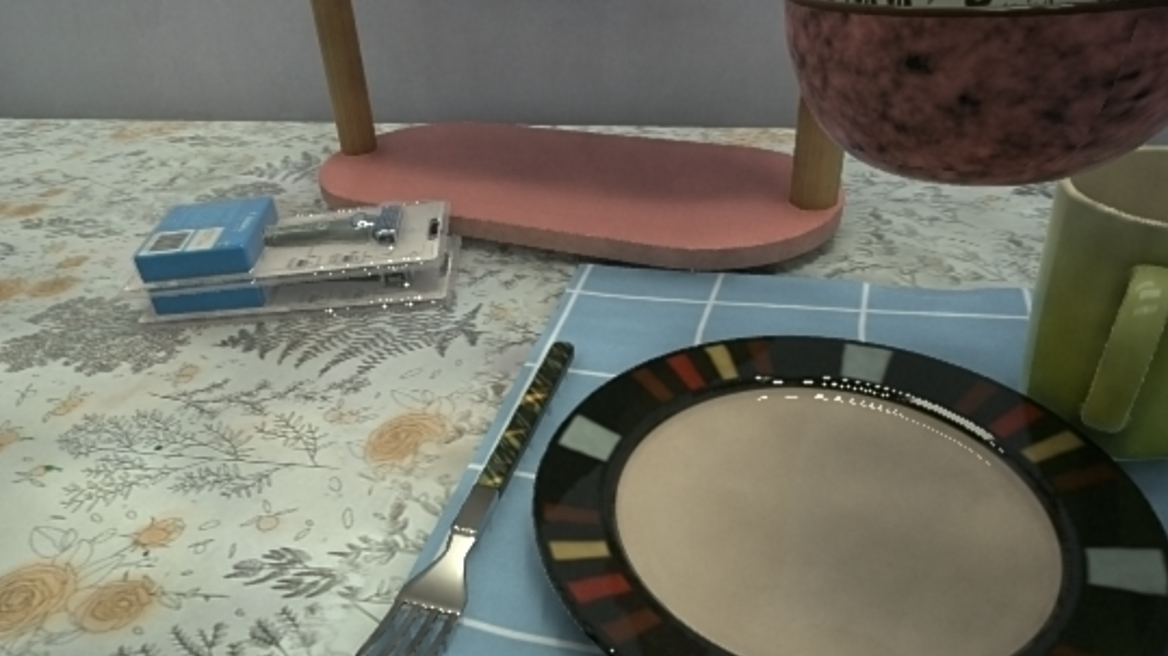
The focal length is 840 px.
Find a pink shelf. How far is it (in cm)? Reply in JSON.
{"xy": [531, 200], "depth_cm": 57.6}
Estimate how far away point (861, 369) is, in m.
0.388
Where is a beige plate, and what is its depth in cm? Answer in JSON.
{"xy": [1023, 607], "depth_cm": 28.3}
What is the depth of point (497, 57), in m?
0.786
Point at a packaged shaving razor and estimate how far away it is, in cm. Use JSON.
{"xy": [328, 247], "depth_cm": 52.6}
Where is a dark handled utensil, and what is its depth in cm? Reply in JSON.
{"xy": [447, 576], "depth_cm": 31.6}
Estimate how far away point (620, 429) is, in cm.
36.5
